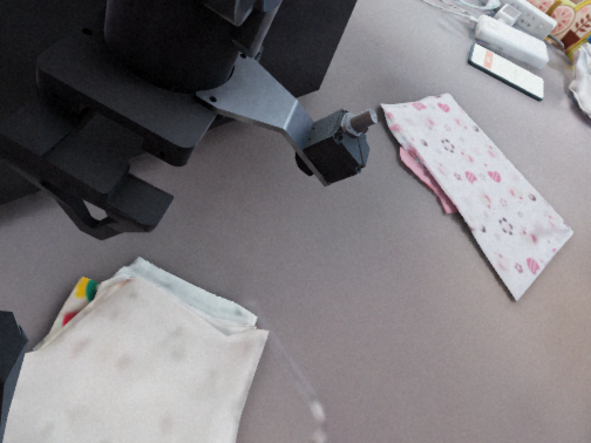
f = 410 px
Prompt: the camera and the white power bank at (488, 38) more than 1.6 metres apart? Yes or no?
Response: no

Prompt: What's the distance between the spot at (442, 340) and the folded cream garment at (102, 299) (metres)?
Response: 0.343

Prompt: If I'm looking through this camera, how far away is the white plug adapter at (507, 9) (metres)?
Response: 0.863

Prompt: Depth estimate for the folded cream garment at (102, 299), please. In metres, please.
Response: 0.334

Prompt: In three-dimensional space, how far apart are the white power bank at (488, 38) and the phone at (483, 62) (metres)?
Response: 0.077

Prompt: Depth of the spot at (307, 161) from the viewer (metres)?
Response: 0.201

